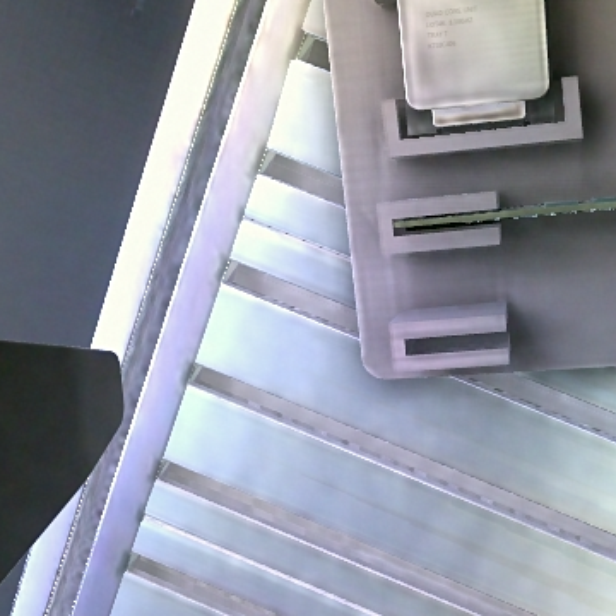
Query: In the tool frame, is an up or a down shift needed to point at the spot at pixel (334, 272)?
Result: down
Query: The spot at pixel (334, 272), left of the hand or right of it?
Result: left
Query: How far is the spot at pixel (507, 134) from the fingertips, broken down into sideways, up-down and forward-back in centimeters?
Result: right by 2.8, up by 3.1, forward by 12.9
